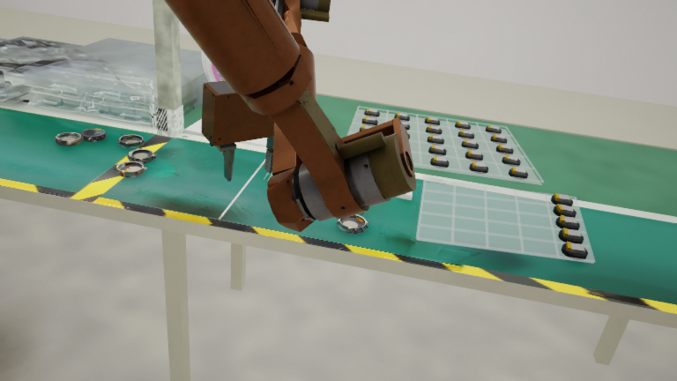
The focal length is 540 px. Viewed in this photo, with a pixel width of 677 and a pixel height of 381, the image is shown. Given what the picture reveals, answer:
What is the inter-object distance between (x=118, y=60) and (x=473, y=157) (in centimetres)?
89.9

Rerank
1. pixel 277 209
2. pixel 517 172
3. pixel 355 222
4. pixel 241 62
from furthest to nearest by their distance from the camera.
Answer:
pixel 517 172 > pixel 355 222 > pixel 277 209 > pixel 241 62

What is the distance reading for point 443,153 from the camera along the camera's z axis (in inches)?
47.10

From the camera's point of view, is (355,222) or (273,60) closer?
(273,60)

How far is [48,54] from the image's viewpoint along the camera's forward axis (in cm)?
144.8

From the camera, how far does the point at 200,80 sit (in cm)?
131.2

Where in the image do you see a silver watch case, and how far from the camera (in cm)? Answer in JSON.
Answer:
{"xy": [126, 170], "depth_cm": 96.9}

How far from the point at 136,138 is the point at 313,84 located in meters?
0.594

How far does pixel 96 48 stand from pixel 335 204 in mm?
1173

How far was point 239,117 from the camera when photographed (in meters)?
0.802

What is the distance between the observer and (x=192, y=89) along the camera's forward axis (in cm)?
127.5

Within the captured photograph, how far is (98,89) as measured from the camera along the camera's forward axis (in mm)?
1148

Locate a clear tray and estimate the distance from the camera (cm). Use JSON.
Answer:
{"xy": [502, 221], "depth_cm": 93.9}

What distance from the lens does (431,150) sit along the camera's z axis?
120.2 cm

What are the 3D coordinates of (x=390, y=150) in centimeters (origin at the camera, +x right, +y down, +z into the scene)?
(4.8, -3.7, 50.2)

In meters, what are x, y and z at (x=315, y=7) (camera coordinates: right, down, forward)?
(-0.032, -0.251, 0.739)

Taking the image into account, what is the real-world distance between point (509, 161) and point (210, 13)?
0.938 metres

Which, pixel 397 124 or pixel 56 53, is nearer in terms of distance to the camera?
pixel 397 124

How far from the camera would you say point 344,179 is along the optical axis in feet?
1.669
